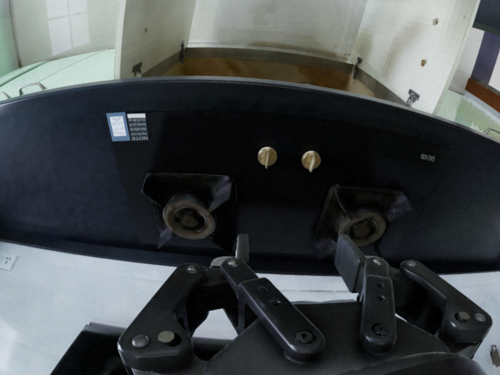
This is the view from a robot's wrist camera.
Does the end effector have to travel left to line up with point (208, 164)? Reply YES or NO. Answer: YES
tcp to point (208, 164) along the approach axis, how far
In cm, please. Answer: roughly 42.0cm
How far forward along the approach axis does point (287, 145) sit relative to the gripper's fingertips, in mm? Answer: roughly 396mm
